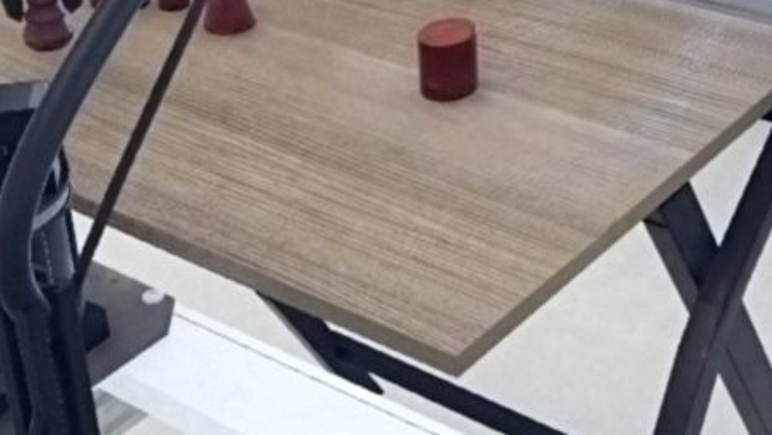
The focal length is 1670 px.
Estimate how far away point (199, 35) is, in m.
1.173
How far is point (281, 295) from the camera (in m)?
0.905
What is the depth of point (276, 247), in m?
0.930
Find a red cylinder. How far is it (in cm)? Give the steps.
Position in the image: (435, 40)
Endpoints: (446, 19), (450, 100)
Size in the image = √((450 − 446)² + (100 − 19)²) = 81 px
Physical size ≈ 5.3 cm
Distance = focal length × physical size / size in the image = 1670 × 5.3 / 81 = 109.3 cm
